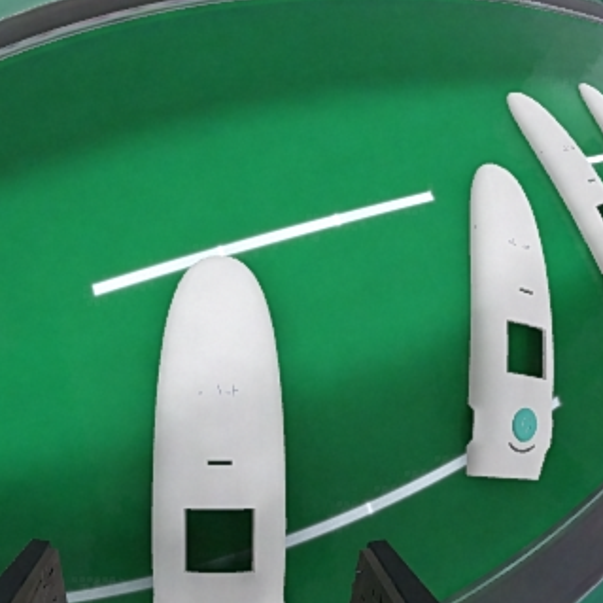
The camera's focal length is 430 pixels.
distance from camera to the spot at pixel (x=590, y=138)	222 millimeters
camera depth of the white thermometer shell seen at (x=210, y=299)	131 millimeters
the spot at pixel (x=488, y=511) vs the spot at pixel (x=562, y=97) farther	The spot at pixel (x=562, y=97)
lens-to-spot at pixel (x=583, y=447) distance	150 millimeters
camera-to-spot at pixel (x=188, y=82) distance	171 millimeters
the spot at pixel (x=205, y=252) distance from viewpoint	144 millimeters
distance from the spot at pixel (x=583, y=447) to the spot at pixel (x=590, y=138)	189 millimeters
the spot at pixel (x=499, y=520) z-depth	133 millimeters
